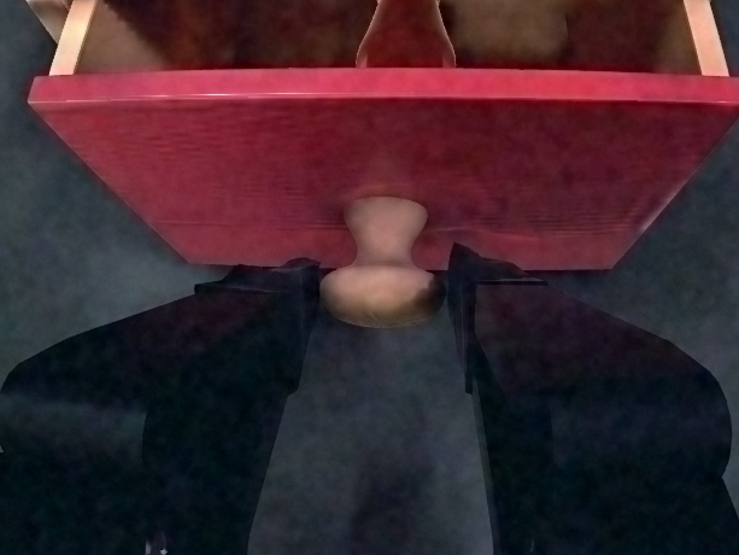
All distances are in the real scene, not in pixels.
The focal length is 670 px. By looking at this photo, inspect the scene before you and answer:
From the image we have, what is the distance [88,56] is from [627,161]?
0.331 ft

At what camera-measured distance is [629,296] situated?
0.19 m

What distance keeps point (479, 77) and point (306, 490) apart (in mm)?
126

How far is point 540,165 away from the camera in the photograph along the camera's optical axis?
11.7 centimetres

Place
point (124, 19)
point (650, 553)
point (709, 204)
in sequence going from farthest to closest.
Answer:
1. point (709, 204)
2. point (124, 19)
3. point (650, 553)

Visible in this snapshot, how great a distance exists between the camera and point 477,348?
11.9 cm

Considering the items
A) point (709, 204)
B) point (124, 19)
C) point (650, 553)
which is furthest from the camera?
point (709, 204)

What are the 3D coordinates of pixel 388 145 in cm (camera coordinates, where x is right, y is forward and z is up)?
(0.3, 11.2, 2.2)

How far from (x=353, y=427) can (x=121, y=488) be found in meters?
0.12

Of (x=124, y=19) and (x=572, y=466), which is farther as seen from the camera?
(x=124, y=19)

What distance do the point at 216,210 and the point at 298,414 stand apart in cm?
6.7

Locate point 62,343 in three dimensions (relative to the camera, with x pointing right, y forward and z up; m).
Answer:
(-0.040, 0.082, -0.010)

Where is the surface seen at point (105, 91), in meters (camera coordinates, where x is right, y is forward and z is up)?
(-0.044, 0.101, 0.029)

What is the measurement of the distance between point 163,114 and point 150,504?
0.06 meters

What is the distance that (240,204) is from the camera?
142 mm

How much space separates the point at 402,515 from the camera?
175mm

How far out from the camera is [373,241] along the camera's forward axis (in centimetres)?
13.6

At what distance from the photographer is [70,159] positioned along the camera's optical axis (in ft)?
0.70

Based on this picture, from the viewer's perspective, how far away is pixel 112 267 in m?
0.20

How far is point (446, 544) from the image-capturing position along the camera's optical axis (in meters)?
0.17

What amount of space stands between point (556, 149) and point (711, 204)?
0.11 meters
